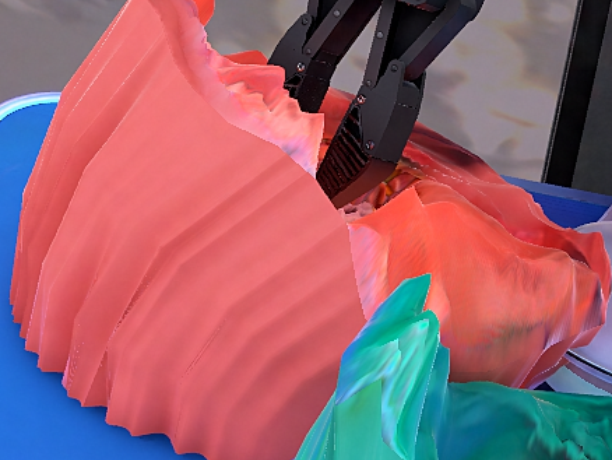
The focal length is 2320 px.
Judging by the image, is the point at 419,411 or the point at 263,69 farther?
the point at 263,69

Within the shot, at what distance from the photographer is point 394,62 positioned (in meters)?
1.185

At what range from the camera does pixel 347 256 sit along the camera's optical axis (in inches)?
44.57

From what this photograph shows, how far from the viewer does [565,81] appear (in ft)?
5.512

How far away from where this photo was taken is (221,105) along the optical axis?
1.143 metres

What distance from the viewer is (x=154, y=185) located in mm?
1154

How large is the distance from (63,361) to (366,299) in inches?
7.19

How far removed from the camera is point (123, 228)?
3.808 ft

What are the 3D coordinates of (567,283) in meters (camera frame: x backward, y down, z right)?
(-1.186, 0.027, 0.133)

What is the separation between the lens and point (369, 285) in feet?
3.716

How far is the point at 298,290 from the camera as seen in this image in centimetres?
113.8

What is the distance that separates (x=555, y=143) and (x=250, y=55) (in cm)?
43.9

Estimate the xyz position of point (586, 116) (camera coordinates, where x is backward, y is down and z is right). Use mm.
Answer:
(-1688, -82, 203)

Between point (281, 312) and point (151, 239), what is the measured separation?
76 millimetres

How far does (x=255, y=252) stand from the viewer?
44.94 inches

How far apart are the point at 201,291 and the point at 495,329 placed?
14.7 cm

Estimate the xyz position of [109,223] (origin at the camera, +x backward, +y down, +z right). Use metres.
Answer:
(-1.166, -0.003, -0.099)

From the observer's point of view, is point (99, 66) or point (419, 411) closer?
point (419, 411)

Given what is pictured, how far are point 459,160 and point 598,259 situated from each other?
0.143m

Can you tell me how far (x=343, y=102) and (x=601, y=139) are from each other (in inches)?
15.29
